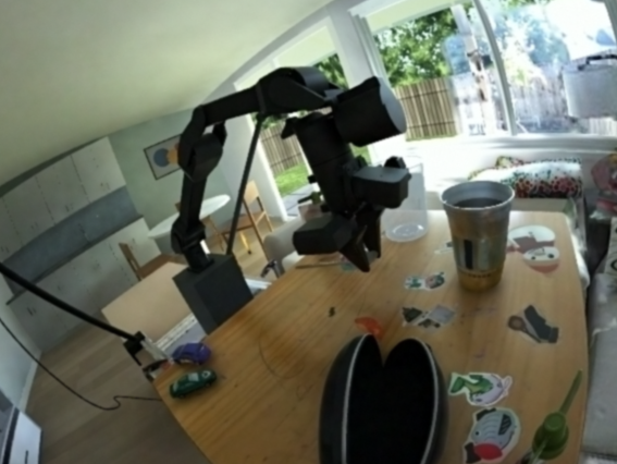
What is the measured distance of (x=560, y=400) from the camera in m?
0.141

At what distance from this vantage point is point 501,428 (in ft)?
0.500

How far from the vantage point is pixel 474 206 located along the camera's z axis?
1.105ft

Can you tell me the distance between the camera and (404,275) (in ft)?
1.338

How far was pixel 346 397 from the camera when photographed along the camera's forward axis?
16.7cm

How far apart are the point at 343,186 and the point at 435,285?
19.3cm

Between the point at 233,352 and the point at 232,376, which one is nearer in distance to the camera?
the point at 232,376

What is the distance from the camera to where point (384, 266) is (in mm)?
448

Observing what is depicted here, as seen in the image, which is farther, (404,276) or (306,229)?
(404,276)

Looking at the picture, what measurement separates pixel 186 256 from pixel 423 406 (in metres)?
0.640

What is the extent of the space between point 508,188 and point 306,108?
262 mm

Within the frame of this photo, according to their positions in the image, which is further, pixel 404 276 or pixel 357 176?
pixel 404 276

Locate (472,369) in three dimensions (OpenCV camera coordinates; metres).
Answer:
(0.166, 0.136, 0.220)

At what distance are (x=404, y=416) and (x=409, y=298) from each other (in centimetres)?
18.0

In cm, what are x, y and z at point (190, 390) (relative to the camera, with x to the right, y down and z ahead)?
(-15.2, 20.6, 29.7)

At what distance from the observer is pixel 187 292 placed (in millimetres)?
681

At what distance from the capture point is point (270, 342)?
0.362 metres
